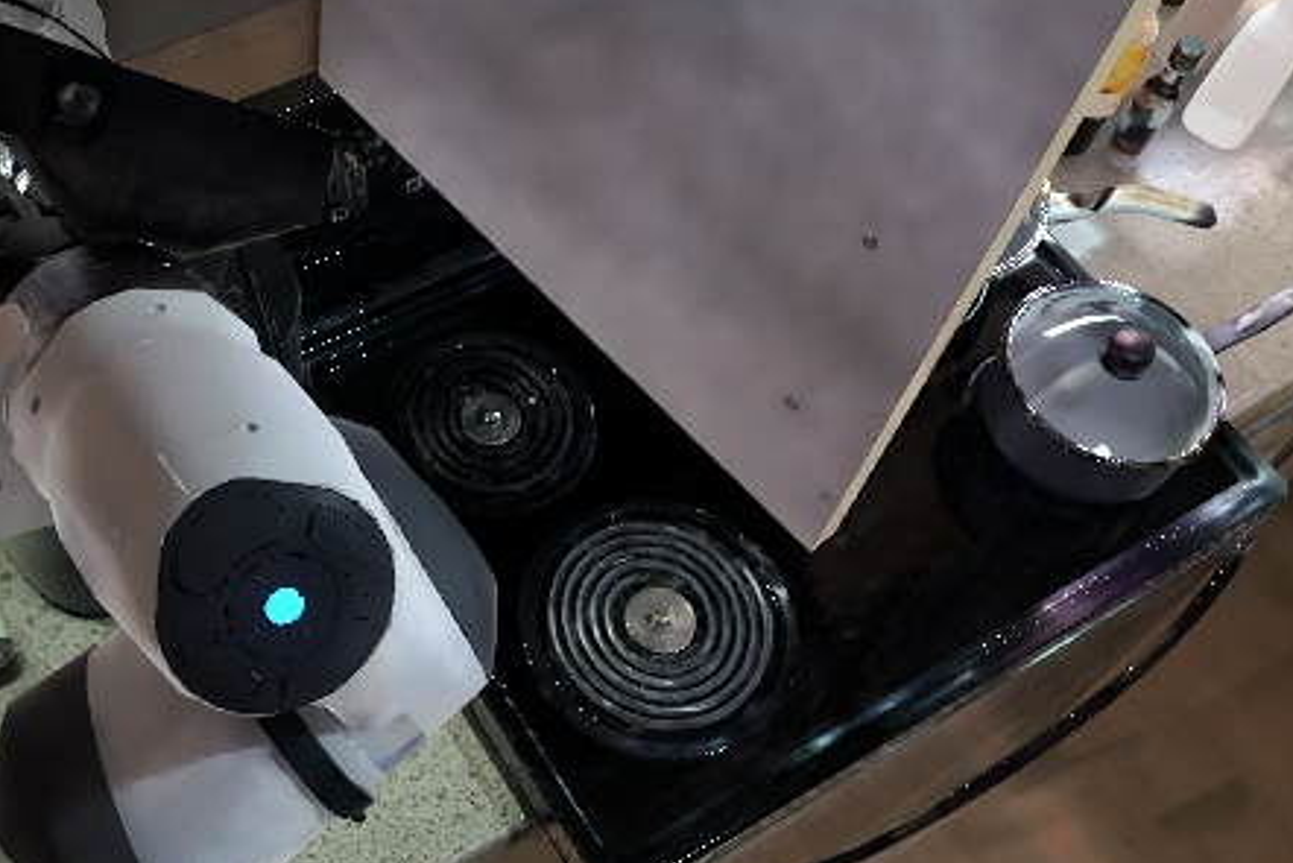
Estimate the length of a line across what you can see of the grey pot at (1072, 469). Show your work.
Physical size ≈ 16.1 cm
Opposite edges: (980, 392), (1139, 496)
Size in the image = sqrt((1139 - 980)^2 + (496 - 392)^2) = 190 px
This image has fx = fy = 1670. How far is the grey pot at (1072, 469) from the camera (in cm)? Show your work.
Depth = focal length * physical size / size in the image = 1670 * 16.1 / 190 = 141.5 cm
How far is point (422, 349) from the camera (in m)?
1.541
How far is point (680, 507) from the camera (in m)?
1.465
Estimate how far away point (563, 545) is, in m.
1.434
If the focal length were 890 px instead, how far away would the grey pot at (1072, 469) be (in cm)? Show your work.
Depth = focal length * physical size / size in the image = 890 * 16.1 / 190 = 75.4 cm
